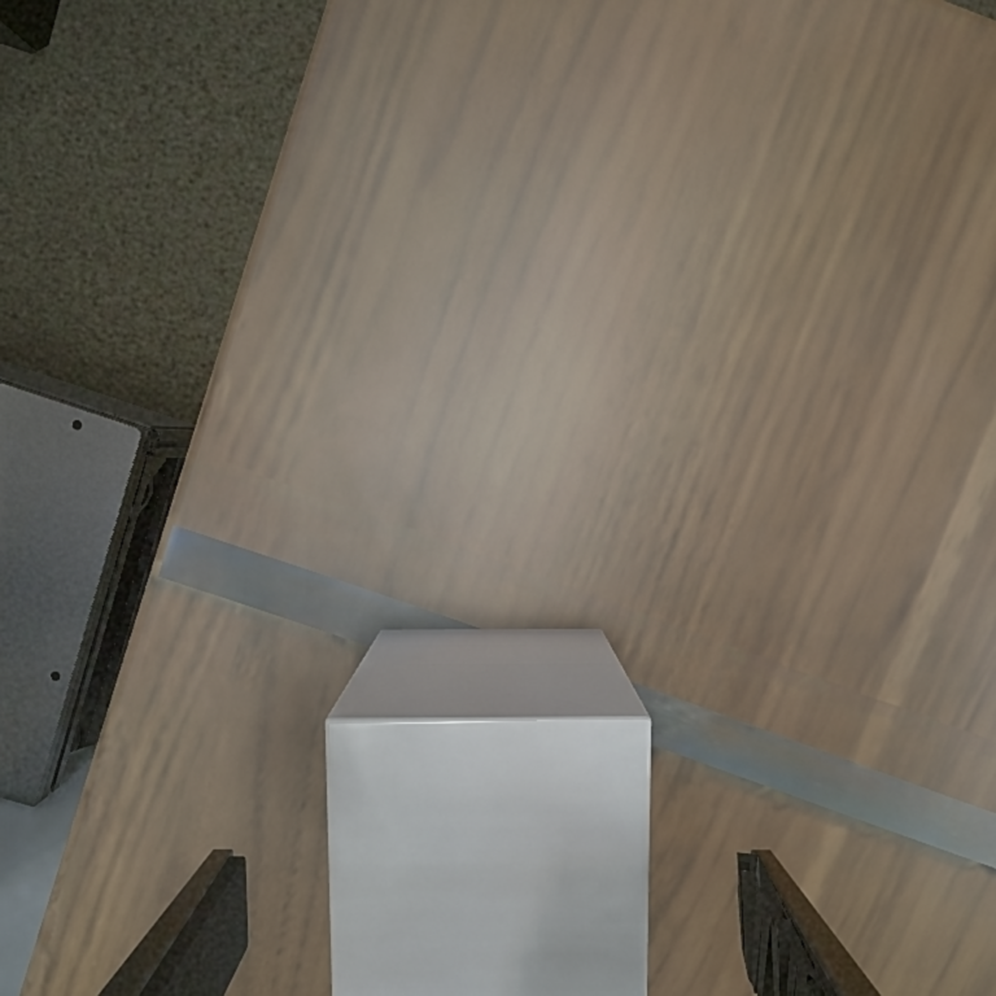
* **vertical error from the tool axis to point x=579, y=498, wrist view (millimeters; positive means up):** 74
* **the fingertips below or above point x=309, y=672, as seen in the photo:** below
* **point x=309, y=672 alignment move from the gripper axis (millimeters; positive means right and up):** (-55, 22)
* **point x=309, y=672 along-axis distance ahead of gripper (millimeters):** 70
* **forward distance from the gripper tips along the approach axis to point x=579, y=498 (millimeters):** 70
